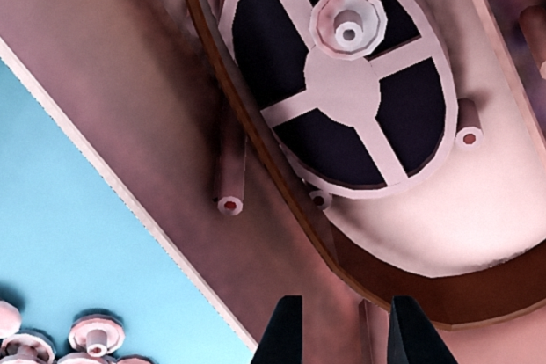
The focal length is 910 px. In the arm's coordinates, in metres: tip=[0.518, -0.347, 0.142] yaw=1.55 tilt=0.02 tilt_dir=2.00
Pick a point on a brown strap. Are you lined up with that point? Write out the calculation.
Brown strap: at (506, 294)
Spot straight below the gripper: (327, 73)
Gap right in the image ≈ 0.048 m
Gap up in the image ≈ -0.066 m
Image right, in the arm's axes = (cos(yaw), sin(yaw)) = (cos(1.55), sin(1.55)) = (0.021, 1.000)
Image up, in the arm's axes = (-sin(yaw), cos(yaw)) = (-1.000, 0.021)
Move = gap right × image right + gap up × image up = 0.048 × (0.021, 1.000) + (-0.066) × (-1.000, 0.021) = (0.067, 0.047) m
Target = tip + move = (0.518, -0.347) + (0.067, 0.047) = (0.585, -0.300) m
Distance to move = √(0.067² + 0.047²) = 0.082 m
Lined up (within 0.02 m)? 0.082 ≥ 0.02, so no
